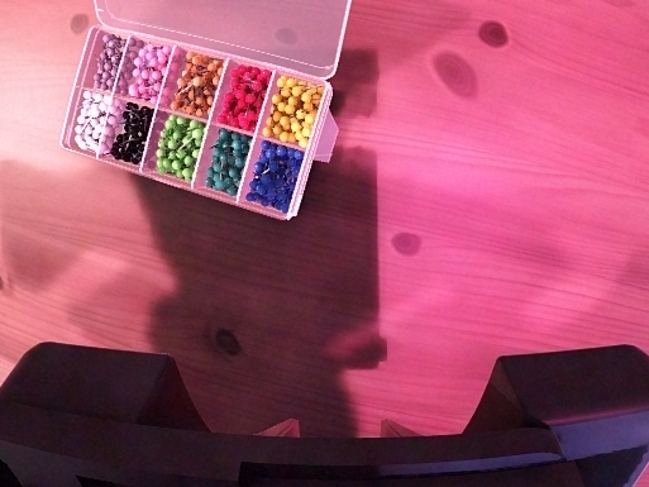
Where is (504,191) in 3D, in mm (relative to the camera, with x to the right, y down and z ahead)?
(86, -24, 221)

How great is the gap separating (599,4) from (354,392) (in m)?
0.239

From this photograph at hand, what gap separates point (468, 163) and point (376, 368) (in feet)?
0.369

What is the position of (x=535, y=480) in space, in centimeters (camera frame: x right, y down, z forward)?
(1.8, 2.0, 3.5)

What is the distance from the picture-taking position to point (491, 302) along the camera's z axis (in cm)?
23.2

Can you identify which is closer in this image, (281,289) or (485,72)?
(485,72)

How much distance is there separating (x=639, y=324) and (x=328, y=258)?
0.579ft

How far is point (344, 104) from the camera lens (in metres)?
0.220

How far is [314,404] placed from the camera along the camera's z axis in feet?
0.821

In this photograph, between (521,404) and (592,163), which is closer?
(521,404)

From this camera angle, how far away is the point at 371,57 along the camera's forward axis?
0.704 feet

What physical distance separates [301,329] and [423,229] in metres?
0.078

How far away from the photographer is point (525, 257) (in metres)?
0.227

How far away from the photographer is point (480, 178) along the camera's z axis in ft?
0.726

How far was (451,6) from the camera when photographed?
0.207 meters

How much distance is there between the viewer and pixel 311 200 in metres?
0.230
